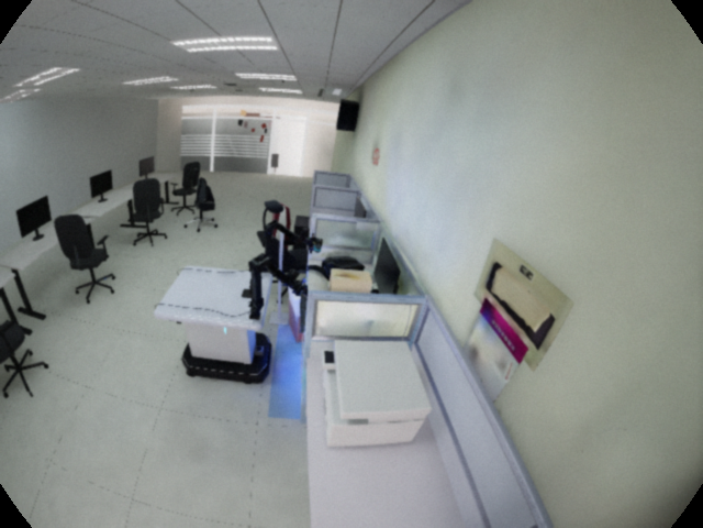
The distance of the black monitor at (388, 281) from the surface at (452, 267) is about 0.58 metres.
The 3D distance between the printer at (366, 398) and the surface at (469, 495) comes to 0.61 metres.
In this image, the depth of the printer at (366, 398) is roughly 1.03 metres.
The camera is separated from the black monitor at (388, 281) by 1.87 metres.
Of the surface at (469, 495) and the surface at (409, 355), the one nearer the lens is the surface at (469, 495).
